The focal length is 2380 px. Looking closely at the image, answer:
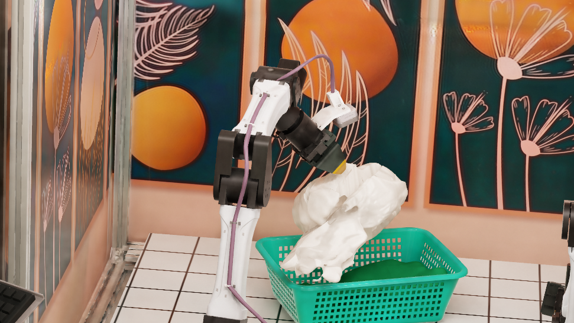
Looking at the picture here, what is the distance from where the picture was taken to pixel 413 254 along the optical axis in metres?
4.698

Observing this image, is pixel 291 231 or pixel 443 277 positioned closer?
pixel 443 277

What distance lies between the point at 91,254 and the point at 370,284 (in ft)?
1.994

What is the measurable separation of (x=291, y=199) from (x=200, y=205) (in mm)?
190

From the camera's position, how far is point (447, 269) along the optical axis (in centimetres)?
456.5

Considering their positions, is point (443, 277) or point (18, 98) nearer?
point (18, 98)

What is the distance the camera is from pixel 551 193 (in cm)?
480.5

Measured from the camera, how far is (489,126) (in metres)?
4.772

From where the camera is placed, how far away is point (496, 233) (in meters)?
4.845

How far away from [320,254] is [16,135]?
0.821m

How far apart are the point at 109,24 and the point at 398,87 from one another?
590 mm

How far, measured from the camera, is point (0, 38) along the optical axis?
3914mm

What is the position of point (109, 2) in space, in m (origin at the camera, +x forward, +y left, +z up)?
(4.664, 0.348, 0.311)

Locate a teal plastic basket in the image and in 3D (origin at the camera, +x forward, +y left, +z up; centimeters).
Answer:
(297, 306), at (443.3, -1.9, -27.0)

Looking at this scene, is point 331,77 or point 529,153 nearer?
point 331,77

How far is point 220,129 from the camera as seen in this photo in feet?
15.847

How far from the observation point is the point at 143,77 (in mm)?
4810

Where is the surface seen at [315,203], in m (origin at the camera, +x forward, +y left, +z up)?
(4.420, -0.054, -0.078)
